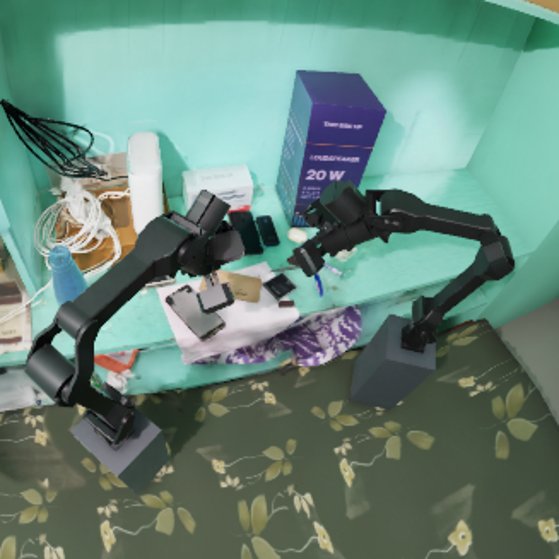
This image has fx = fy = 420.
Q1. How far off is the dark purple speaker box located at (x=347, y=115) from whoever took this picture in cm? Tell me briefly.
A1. It's about 93.6 centimeters away.

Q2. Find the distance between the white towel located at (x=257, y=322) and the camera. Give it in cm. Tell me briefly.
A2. It's 102.5 centimeters away.

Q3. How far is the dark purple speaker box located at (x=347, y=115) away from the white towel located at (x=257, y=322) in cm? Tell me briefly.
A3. About 54.4 centimeters.

